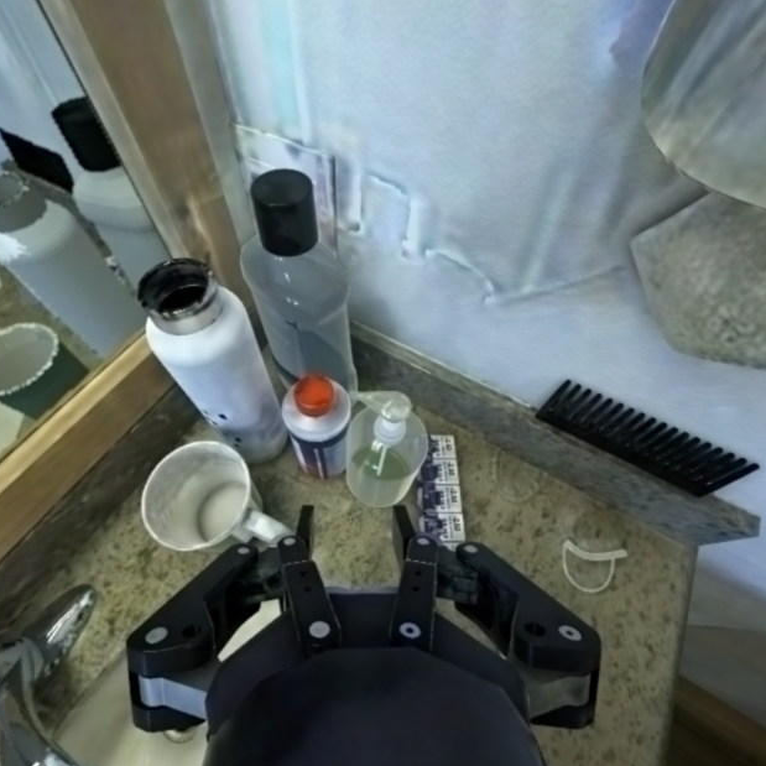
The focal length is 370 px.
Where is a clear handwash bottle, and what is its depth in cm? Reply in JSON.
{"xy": [373, 479], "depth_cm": 31.9}
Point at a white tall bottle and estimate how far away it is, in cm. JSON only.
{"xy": [223, 343], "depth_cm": 25.2}
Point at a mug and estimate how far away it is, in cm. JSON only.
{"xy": [207, 511], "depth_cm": 40.4}
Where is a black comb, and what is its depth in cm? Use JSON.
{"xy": [592, 436], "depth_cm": 35.2}
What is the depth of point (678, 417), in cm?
29.8
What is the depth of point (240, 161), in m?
0.350
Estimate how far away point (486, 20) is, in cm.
18.6
